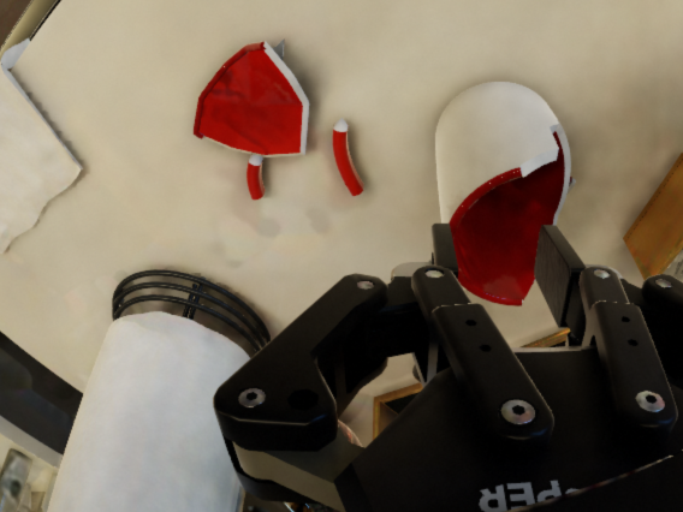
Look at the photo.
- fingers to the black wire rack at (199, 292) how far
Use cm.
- 28.7 cm
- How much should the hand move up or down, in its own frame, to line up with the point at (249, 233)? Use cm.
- down by 6.4 cm
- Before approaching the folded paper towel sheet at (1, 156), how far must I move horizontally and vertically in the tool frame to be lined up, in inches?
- left by 14.7 in and up by 1.0 in
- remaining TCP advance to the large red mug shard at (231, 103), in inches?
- 5.0 in
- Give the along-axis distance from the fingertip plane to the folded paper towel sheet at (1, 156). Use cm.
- 12.3 cm
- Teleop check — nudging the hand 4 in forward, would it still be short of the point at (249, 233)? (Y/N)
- Y
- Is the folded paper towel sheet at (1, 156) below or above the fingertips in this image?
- above
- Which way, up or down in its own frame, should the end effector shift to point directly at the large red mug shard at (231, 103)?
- up
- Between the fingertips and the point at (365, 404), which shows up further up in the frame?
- the fingertips
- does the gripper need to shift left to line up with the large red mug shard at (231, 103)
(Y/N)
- Y
